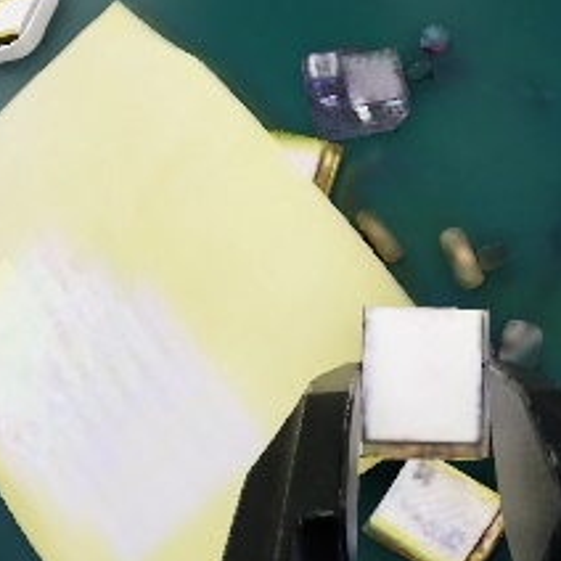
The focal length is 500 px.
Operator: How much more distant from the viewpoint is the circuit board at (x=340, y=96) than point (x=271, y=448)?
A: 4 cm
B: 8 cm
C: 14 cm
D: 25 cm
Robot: B
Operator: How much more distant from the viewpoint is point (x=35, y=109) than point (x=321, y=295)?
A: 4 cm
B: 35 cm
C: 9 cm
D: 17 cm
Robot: A
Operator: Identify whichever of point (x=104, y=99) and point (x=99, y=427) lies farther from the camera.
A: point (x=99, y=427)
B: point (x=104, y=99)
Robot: B
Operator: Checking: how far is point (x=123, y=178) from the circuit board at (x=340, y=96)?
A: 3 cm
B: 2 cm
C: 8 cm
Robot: C
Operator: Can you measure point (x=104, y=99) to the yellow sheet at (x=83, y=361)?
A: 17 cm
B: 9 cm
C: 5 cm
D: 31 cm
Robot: B
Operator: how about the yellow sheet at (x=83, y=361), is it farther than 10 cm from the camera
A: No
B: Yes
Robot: B
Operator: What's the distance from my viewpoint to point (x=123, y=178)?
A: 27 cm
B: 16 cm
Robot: B
